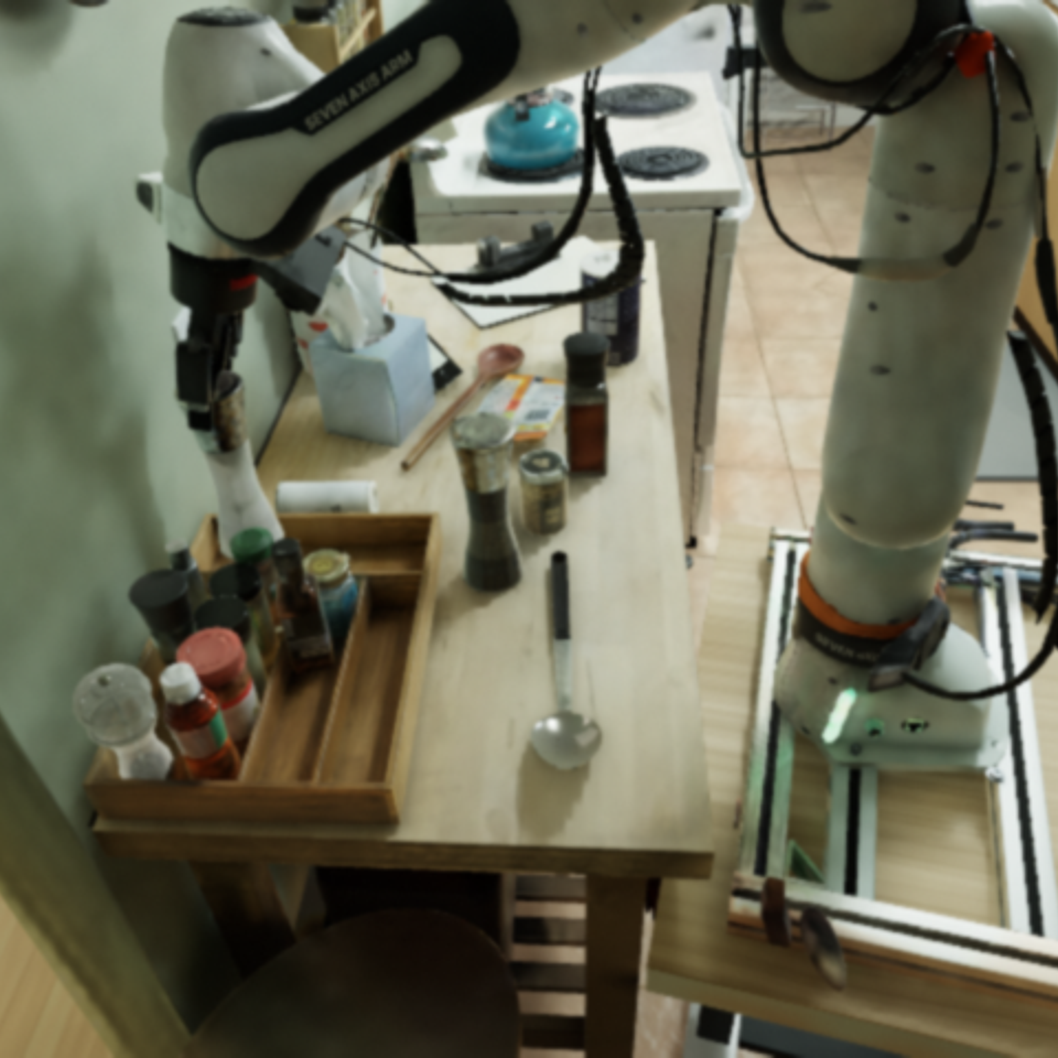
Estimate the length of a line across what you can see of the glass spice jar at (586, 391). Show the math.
True size ~ 18.1 cm
Opposite edges: (586, 330), (586, 478)
Apparent size = 478 - 330 = 148 px
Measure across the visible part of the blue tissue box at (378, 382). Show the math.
True size ~ 15.4 cm
Opposite edges: (317, 395), (431, 372)
Apparent size = sqrt((431 - 317)**2 + (395 - 372)**2) = 116 px
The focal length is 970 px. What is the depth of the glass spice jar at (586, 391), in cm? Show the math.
Distance from the camera = focal length * true size / apparent size = 970 * 18.1 / 148 = 118.6 cm
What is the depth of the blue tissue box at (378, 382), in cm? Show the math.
Distance from the camera = focal length * true size / apparent size = 970 * 15.4 / 116 = 128.8 cm
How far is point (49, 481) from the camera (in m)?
0.785
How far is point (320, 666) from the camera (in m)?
0.954
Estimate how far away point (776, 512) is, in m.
2.551
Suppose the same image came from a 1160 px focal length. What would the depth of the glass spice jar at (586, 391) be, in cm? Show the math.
Distance from the camera = focal length * true size / apparent size = 1160 * 18.1 / 148 = 141.9 cm
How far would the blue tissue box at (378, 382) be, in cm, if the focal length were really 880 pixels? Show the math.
Distance from the camera = focal length * true size / apparent size = 880 * 15.4 / 116 = 116.8 cm
